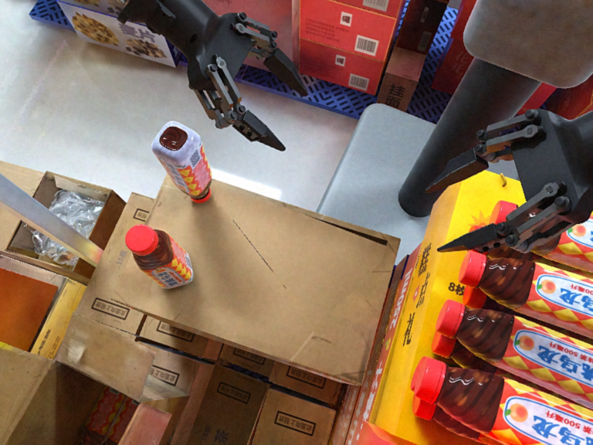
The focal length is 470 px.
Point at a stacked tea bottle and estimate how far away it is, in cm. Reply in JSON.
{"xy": [526, 280], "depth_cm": 50.0}
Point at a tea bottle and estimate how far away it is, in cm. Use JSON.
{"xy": [167, 144], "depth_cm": 66.1}
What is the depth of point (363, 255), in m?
0.825
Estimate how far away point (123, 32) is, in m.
1.820
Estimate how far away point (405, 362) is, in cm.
63.5
